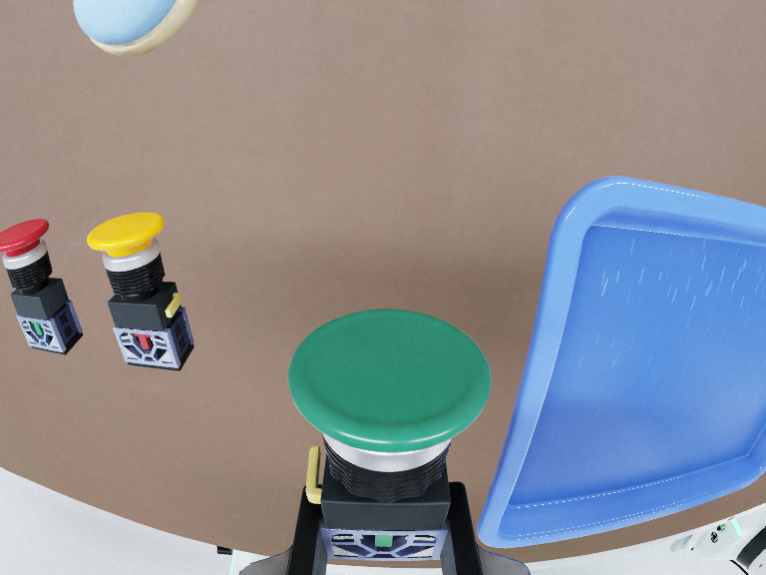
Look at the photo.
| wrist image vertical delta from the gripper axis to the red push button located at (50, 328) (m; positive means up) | 0.012 |
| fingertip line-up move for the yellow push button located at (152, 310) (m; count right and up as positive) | -0.109, 0.027 |
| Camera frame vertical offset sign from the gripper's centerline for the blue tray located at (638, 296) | up |
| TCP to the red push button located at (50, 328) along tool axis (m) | 0.076 |
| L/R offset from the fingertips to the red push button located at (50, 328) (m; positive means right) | -0.193 |
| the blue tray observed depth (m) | 0.190 |
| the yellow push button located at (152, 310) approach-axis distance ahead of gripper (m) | 0.073 |
